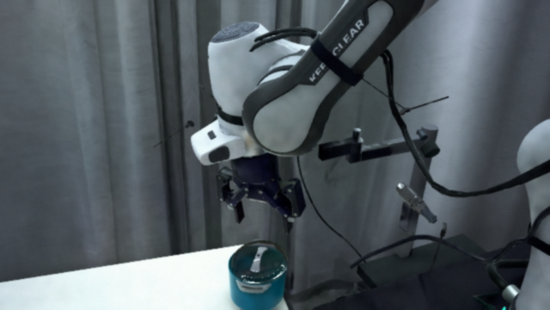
what depth is the teal pot located at x=260, y=295 at Around 86.3 cm.
Quick one: depth of the point at x=512, y=275? It's 95.9 cm away.
Depth of the point at x=444, y=278 from the viewer? 94.3 cm, roughly.
Which one's further back, the point at x=416, y=170 or the point at x=514, y=294? It's the point at x=416, y=170.
